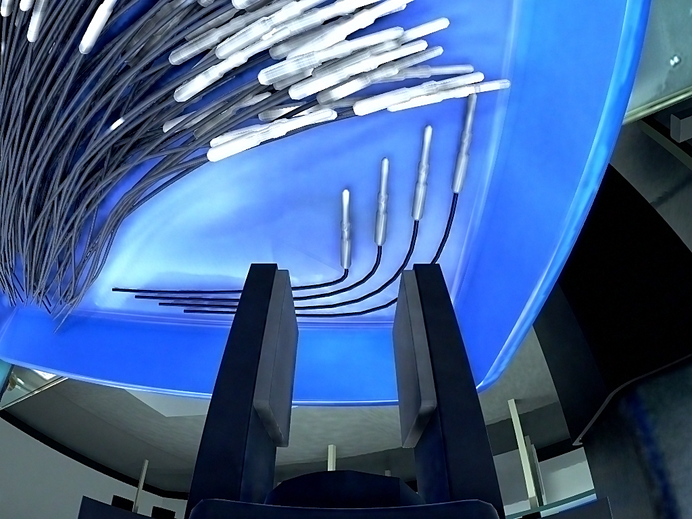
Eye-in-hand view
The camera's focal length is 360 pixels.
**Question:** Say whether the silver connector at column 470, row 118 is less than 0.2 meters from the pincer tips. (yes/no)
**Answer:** yes

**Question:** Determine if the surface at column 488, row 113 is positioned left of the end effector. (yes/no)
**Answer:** no

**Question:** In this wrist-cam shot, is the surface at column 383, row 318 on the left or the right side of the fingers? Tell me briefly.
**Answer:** Hmm, right.

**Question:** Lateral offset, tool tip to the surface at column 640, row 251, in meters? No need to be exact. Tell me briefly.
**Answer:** My estimate is 0.29 meters to the right.

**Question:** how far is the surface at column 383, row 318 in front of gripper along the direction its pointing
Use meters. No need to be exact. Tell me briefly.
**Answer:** 0.06 meters.

